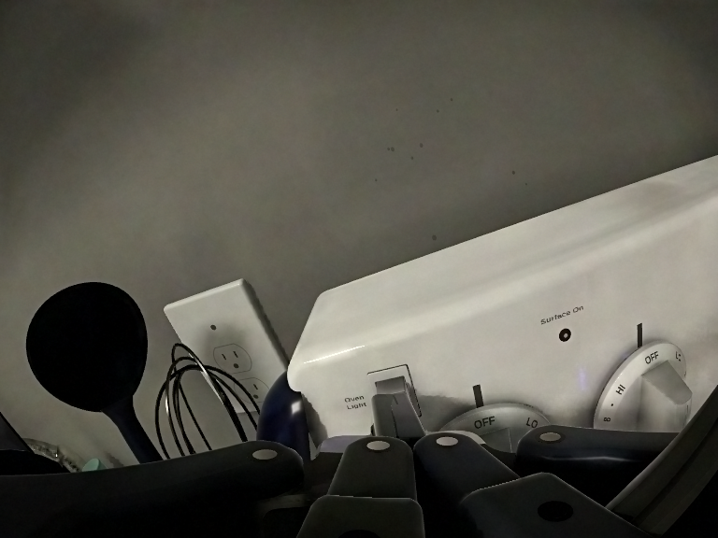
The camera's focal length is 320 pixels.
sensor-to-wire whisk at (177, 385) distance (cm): 13
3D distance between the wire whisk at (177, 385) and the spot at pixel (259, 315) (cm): 10
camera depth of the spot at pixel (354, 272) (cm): 21
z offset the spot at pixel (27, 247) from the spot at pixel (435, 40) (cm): 7
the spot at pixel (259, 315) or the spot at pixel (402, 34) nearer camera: spot at pixel (402, 34)
